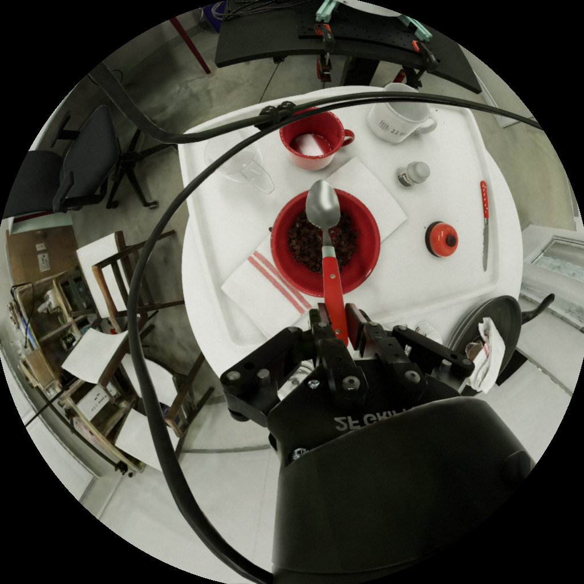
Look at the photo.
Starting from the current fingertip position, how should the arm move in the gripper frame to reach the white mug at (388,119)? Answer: right 11.1 cm; up 25.6 cm; forward 13.6 cm
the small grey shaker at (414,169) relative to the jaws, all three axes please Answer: right 15.3 cm; up 17.5 cm; forward 13.6 cm
